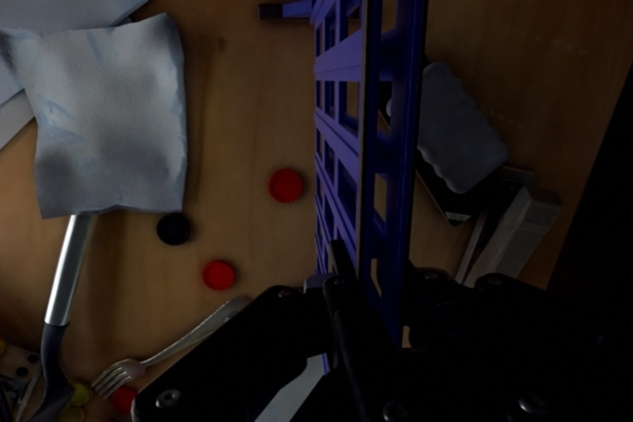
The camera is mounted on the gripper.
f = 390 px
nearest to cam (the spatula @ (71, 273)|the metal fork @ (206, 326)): the spatula
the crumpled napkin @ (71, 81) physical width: 5.0in
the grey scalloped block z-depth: 12.8in
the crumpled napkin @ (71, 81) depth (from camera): 12.7in
